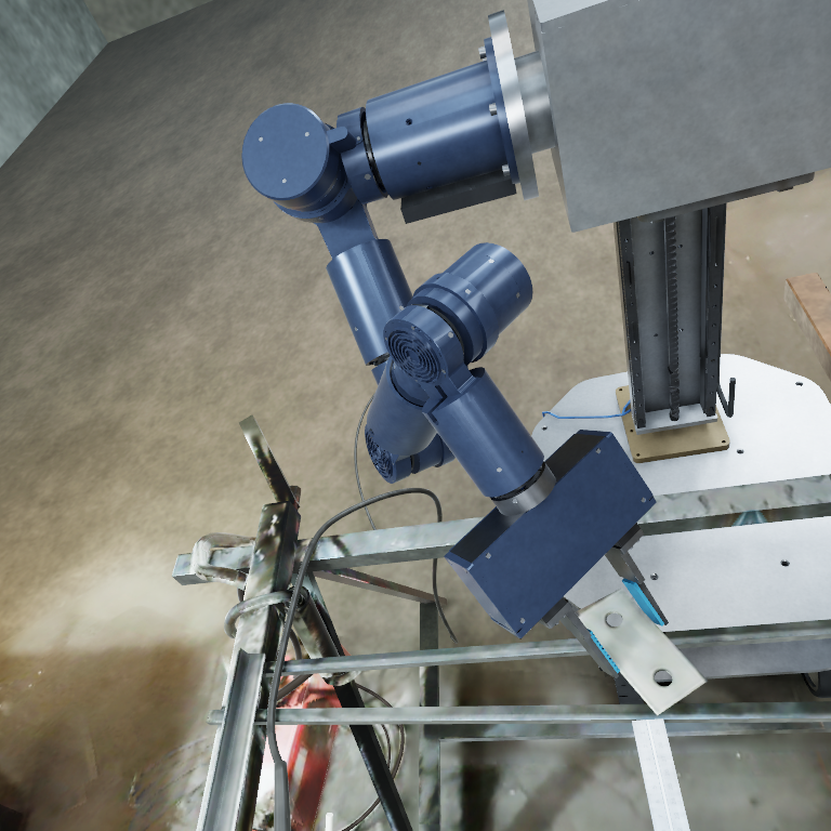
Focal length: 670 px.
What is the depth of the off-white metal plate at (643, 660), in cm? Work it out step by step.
Real size ≈ 4.9 cm
Edge pixels: (617, 667), (661, 630)
Apparent size = √((661 - 617)² + (667 - 630)²) = 57 px
Distance from the camera = focal length × real size / apparent size = 670 × 4.9 / 57 = 57.6 cm
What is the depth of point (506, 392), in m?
2.045
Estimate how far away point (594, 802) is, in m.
1.279
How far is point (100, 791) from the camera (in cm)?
163.4
